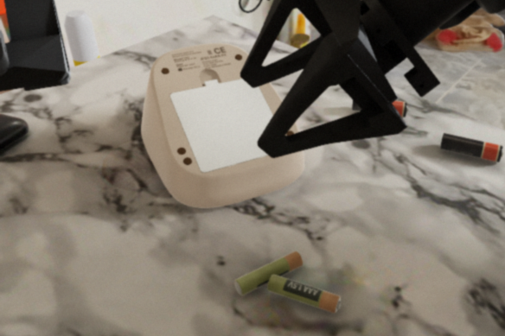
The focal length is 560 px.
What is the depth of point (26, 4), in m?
0.257
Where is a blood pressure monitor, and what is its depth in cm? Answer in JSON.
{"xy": [157, 135], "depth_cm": 40.6}
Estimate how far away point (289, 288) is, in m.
0.329
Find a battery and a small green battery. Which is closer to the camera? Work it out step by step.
Battery: at (476, 148), depth ≈ 45.8 cm
Small green battery: at (311, 292), depth ≈ 32.6 cm
Comparison: 32.6 < 45.8
Answer: small green battery
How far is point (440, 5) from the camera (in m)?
0.310
